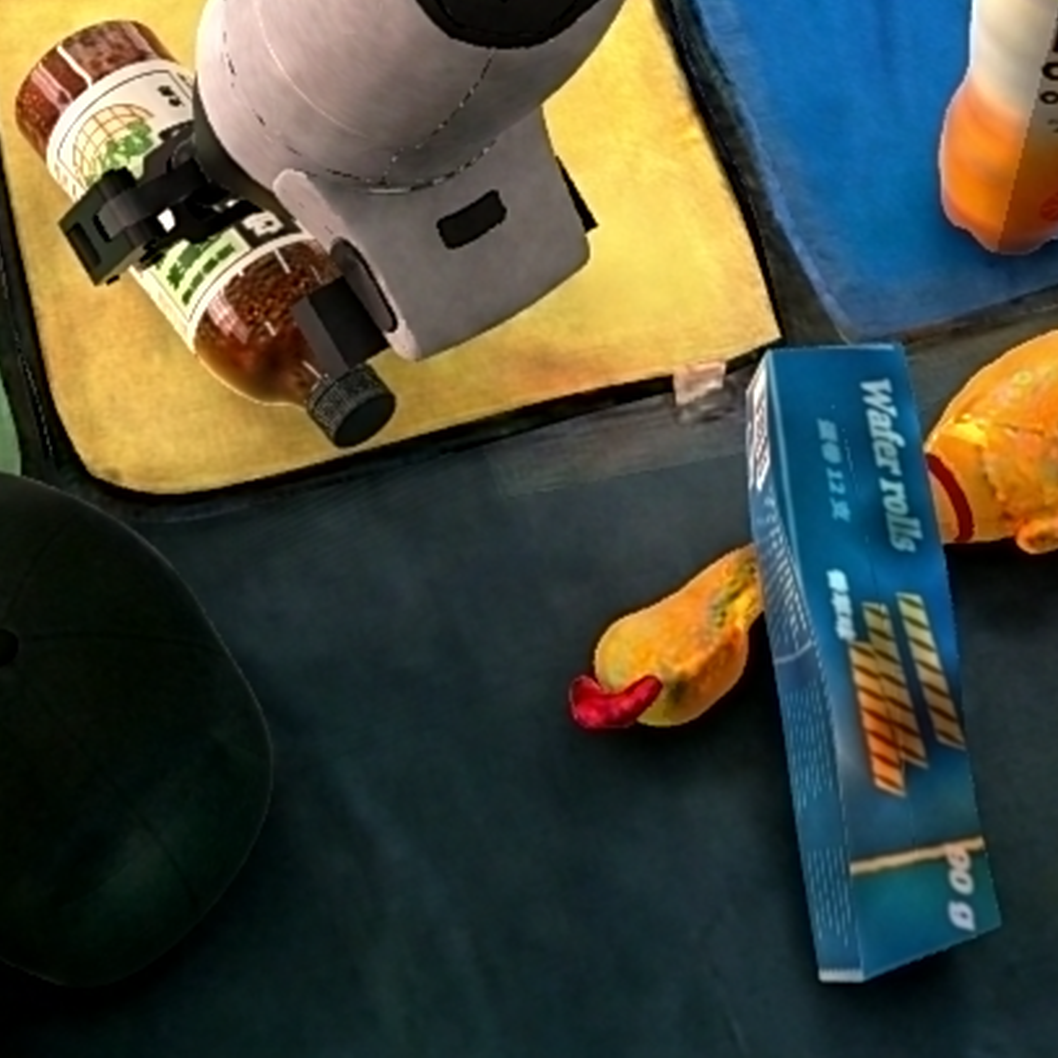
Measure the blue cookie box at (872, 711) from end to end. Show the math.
Real size ≈ 20.9 cm
Edge pixels: (817, 348), (911, 961)
Apparent size = sqrt((911 - 817)^2 + (961 - 348)^2) = 620 px
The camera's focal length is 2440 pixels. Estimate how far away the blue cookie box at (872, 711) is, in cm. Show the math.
Depth = focal length * real size / apparent size = 2440 * 20.9 / 620 = 82.3 cm
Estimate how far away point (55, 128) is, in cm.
92.6
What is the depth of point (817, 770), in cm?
82.1
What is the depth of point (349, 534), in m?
0.90
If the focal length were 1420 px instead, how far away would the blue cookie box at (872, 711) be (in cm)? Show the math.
Depth = focal length * real size / apparent size = 1420 * 20.9 / 620 = 47.9 cm
